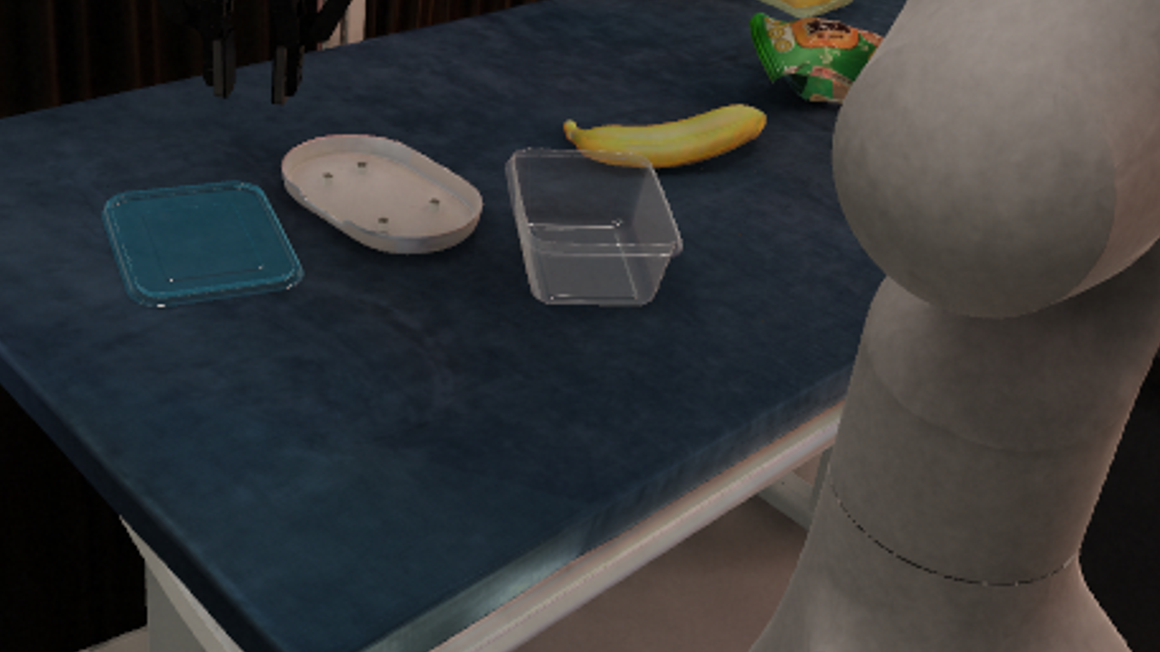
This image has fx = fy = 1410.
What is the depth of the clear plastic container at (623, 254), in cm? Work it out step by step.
Physical span: about 11.2 cm
Opposite edges: (517, 227), (677, 227)
Apparent span = 677 - 517 = 160 px
Depth = focal length * physical span / apparent span = 1410 * 11.2 / 160 = 98.7 cm
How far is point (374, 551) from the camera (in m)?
0.73
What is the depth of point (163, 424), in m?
0.80
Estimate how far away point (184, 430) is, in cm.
79.5
